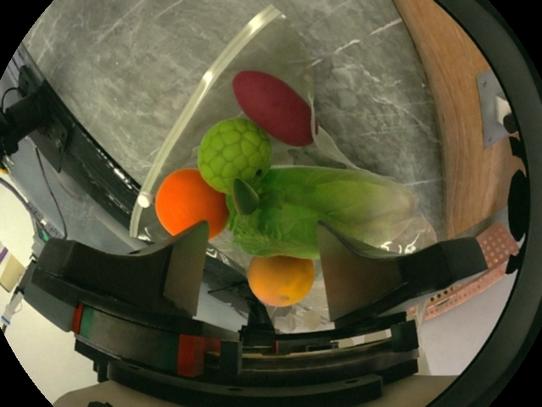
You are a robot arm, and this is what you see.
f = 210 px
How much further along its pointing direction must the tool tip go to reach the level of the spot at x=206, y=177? 3.3 centimetres.
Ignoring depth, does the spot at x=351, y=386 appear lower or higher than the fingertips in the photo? Lower.
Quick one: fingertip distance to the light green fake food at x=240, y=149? 5.1 centimetres.
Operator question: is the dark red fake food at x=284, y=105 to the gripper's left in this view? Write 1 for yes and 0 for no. 0
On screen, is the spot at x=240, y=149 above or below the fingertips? Above.
